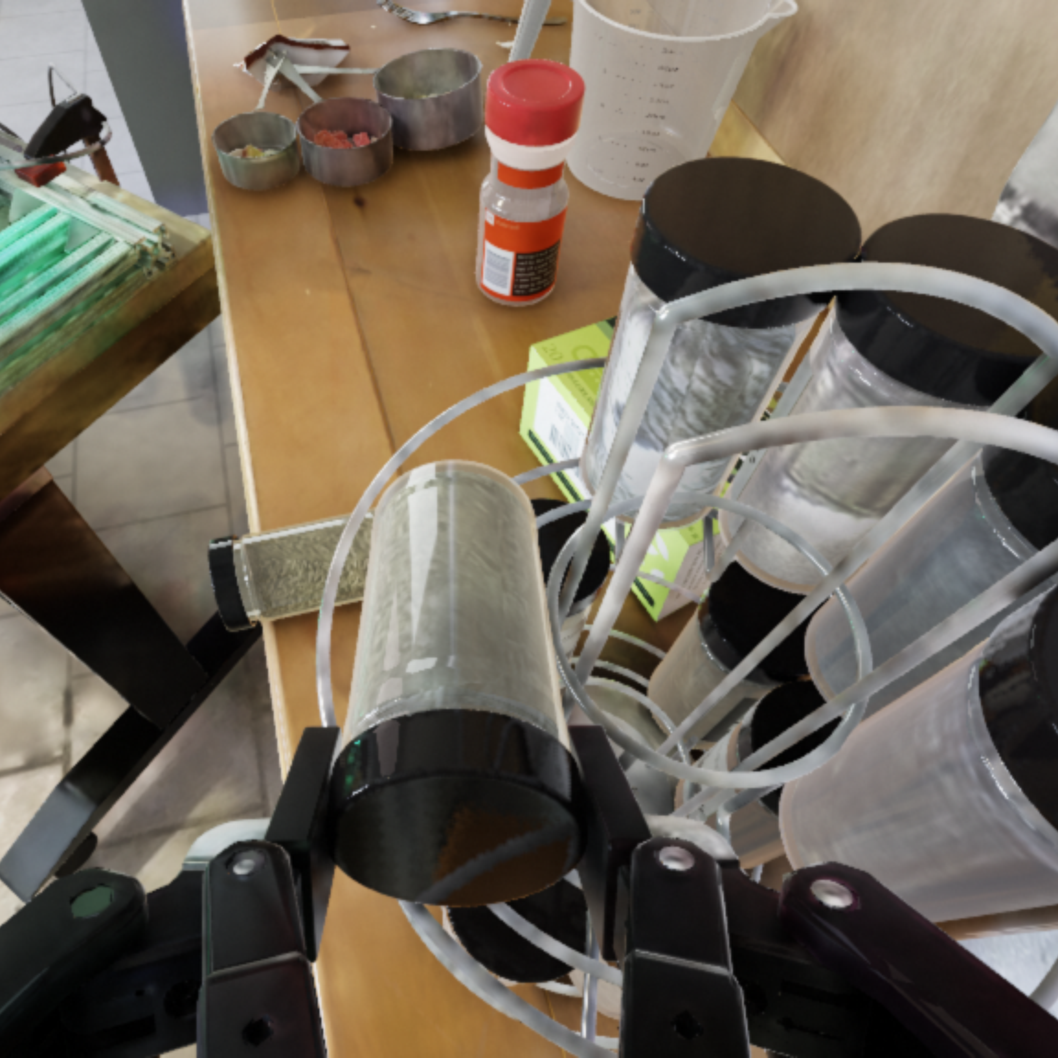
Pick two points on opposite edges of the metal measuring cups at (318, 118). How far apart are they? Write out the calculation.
Actual span ≈ 19.6 cm
Endpoints: (227, 118), (483, 118)
Span in the image = 483 - 227 = 256 px
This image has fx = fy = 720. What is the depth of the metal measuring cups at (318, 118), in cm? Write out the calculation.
Depth = focal length × actual span / span in the image = 720 × 19.6 / 256 = 55.1 cm
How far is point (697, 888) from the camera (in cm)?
9.3
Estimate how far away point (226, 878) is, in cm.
9.5
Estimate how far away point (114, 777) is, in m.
1.038
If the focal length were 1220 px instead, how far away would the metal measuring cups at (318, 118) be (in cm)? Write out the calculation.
Depth = focal length × actual span / span in the image = 1220 × 19.6 / 256 = 93.4 cm
